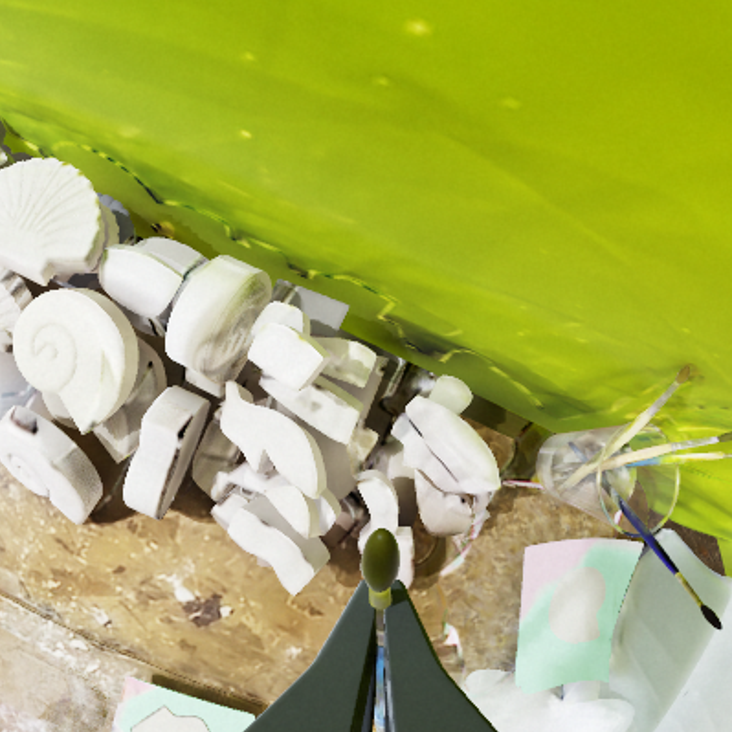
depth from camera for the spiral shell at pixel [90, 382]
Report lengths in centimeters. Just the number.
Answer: 25.9
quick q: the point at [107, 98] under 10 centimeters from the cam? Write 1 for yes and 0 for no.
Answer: 0
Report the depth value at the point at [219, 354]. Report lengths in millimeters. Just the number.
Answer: 267
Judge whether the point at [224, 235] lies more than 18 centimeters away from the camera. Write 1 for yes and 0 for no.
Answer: 1
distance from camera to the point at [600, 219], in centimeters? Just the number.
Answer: 15.2
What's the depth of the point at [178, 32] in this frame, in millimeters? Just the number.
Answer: 136
